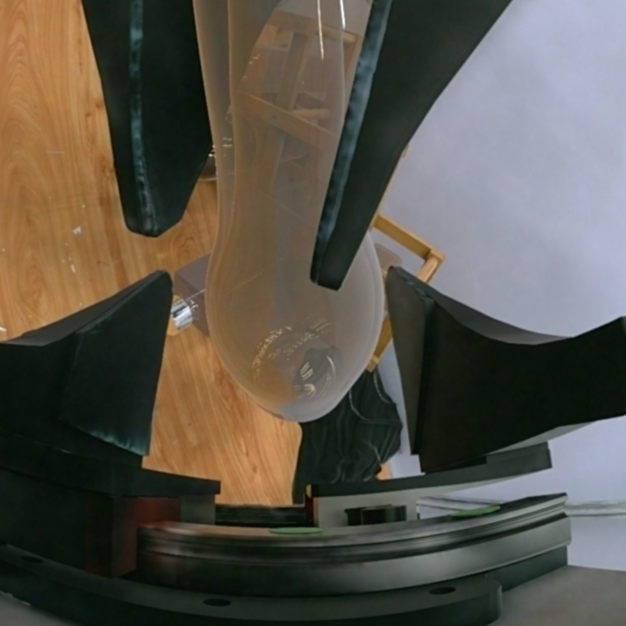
What is the depth value of the point at column 581, row 37? Reply in plain English.
I'd estimate 361 mm.
Quick one: depth of the point at column 489, row 618? Reply in plain English.
Roughly 22 mm.
What's the range from the camera to the point at column 371, row 437? Reply in plain English.
696 mm.
Does the point at column 457, row 500 lie farther from the camera than the point at column 518, row 528? Reply YES or NO.
YES
camera to the point at column 540, row 24 distance pls
Reply in plain English.
The depth is 392 mm.
Give the depth of the point at column 522, row 64 relative to the camera. Reply in plain English.
It's about 438 mm away.
If you stretched a string from the point at column 540, row 24 straight to the point at column 518, row 528, how long would it be? Reply in plain English.
That's roughly 692 mm.
